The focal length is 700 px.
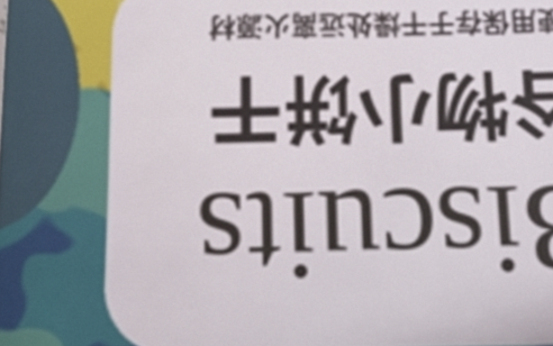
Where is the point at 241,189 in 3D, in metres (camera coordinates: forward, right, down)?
(0.064, -0.003, 0.001)

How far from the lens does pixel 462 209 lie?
0.063m

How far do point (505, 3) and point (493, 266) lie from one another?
0.081 feet

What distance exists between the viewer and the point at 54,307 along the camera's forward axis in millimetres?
64

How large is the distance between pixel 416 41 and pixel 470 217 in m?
0.017

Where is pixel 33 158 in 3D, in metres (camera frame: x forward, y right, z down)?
(0.065, -0.022, -0.001)

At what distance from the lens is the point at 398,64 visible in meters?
0.064

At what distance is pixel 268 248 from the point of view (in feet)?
0.209

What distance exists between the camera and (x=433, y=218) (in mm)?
63

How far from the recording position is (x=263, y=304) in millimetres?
63

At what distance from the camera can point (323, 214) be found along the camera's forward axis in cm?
6.4

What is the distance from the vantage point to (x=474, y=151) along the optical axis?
6.3cm

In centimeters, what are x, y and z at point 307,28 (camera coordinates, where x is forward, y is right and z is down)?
(6.5, 0.3, -1.4)

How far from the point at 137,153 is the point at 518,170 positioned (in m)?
0.035

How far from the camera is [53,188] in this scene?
65 mm
